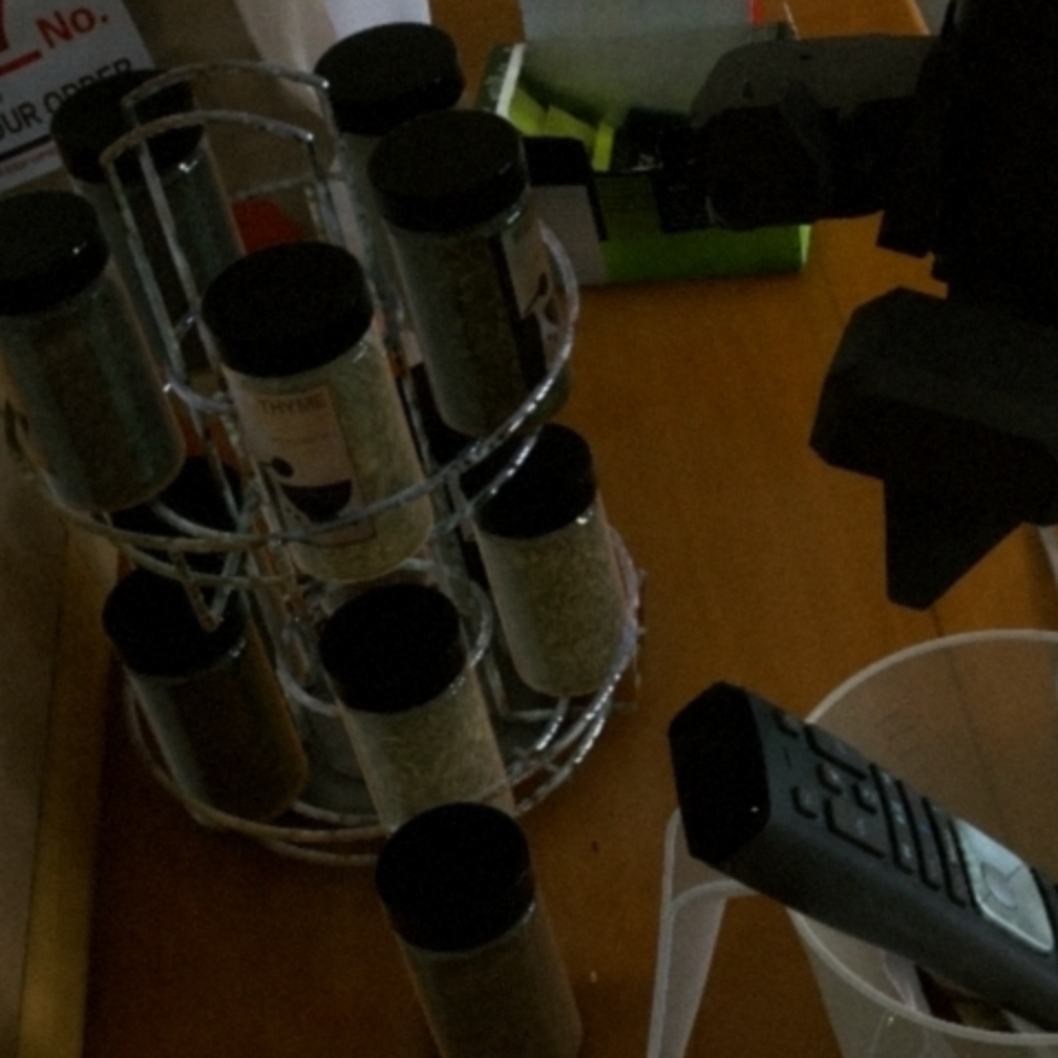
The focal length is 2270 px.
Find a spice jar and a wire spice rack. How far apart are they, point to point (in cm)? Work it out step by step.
Spice jar: at (321, 453), depth ≈ 61.2 cm
Wire spice rack: at (332, 767), depth ≈ 78.2 cm
Offset across the image ≈ 10.3 cm
Depth offset = 78.2 - 61.2 = 17.0 cm
Distance = √(offset across the image² + depth offset²) = √(10.3² + 17.0²) = 19.9 cm
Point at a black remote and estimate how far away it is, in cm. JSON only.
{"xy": [820, 858], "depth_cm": 54.6}
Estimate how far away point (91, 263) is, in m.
0.64
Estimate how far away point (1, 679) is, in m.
0.73
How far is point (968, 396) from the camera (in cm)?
49.6
